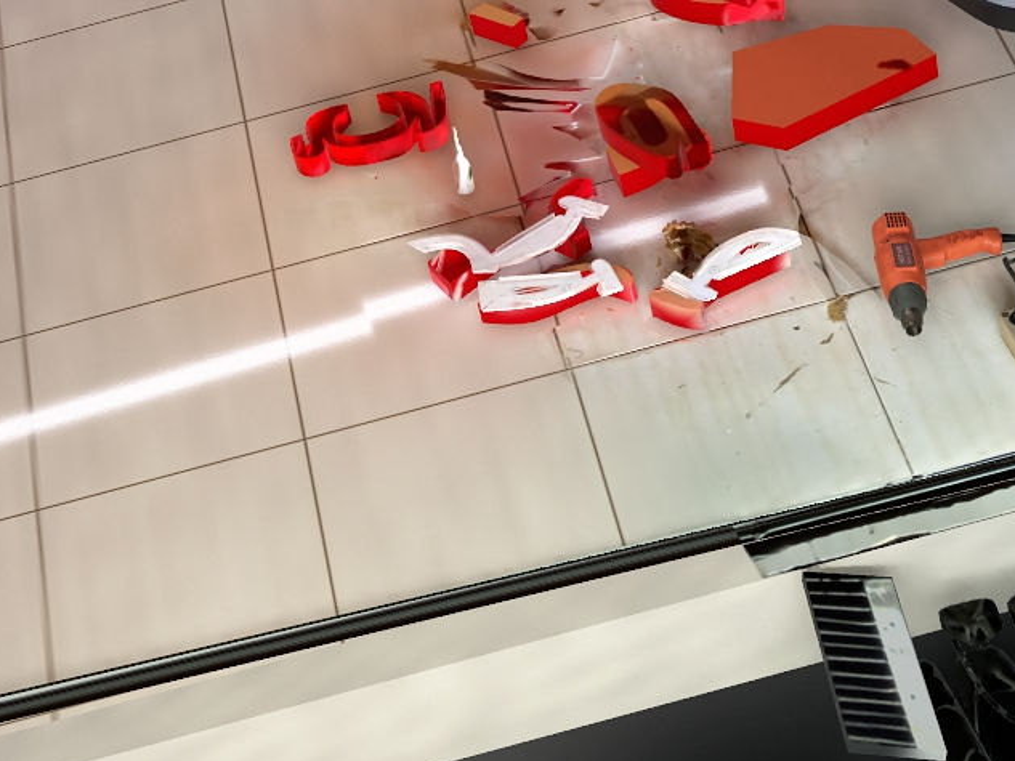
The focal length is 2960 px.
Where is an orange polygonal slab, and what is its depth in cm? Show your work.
Pixel: (836, 66)
Edge pixels: (731, 109), (932, 51)
Span in pixels = sqrt((932 - 731)**2 + (109 - 51)**2) = 209 px
Real span ~ 33.6 cm
Distance from the camera = focal length * real span / span in pixels = 2960 * 33.6 / 209 = 475.9 cm
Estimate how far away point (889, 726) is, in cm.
381.2
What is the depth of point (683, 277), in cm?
443.7
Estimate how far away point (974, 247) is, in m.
4.395
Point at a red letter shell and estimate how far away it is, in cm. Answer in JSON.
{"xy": [408, 106], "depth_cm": 495.7}
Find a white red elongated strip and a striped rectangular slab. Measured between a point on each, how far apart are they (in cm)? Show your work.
White red elongated strip: pixel (499, 287), depth ~ 450.9 cm
Striped rectangular slab: pixel (873, 678), depth ~ 386.9 cm
Gap in the image plane ~ 71.9 cm
Depth gap = 450.9 - 386.9 = 64.0 cm
Distance = sqrt(gap in the image plane**2 + depth gap**2) = sqrt(71.9**2 + 64.0**2) = 96.3 cm
